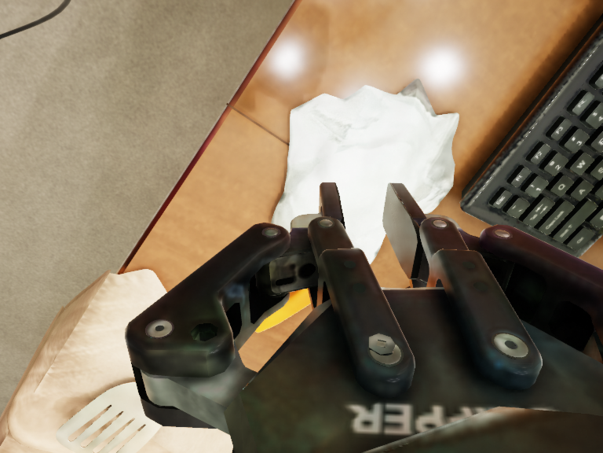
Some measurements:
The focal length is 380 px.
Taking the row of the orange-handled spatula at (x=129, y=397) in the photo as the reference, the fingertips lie above it.
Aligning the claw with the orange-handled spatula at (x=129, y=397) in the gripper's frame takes 18.8 centimetres left and 24.0 centimetres down.
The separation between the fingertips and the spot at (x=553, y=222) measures 21.0 centimetres.
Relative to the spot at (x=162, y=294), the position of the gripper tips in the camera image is higher.
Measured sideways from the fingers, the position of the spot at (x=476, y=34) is 8.7 centimetres right.
